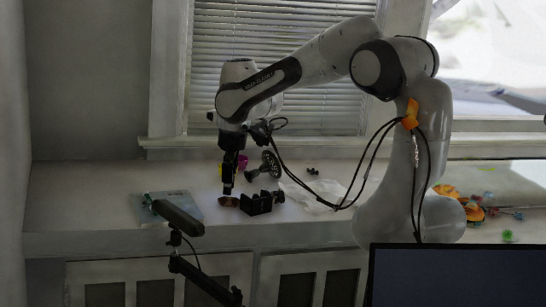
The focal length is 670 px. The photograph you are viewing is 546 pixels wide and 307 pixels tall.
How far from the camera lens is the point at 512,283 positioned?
3.491 ft

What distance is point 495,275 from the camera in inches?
41.67

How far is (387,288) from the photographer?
3.394 feet

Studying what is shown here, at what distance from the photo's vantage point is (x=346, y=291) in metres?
1.882

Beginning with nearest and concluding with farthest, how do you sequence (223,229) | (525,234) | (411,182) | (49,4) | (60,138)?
(411,182) < (223,229) < (49,4) < (60,138) < (525,234)

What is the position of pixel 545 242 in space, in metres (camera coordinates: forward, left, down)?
(2.228, -0.913, 0.299)

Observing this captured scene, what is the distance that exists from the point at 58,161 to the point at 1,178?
0.795 m

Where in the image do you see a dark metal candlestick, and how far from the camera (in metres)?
[264, 167], 1.936 metres

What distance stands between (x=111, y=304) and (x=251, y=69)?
69.9 centimetres

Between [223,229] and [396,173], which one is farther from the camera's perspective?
[223,229]

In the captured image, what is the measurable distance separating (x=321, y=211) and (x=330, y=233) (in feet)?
0.210

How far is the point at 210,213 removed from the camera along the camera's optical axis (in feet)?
5.632

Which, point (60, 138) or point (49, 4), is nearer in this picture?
point (49, 4)

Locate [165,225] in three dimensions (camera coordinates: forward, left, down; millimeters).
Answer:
(1622, 261, 176)

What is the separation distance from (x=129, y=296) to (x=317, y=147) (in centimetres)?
77.8

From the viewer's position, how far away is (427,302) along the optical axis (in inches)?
41.21

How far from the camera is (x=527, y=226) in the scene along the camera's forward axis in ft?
7.683

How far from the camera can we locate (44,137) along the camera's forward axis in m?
1.925
